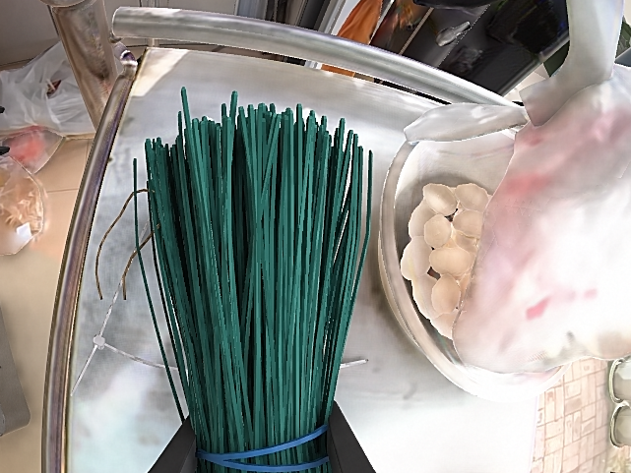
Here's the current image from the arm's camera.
tool tip to the crumpled plastic bag at pixel (537, 276) along axis: 21 millimetres.
the crumpled plastic bag at pixel (537, 276) left-right offset from the jaws: 90 millimetres to the right.
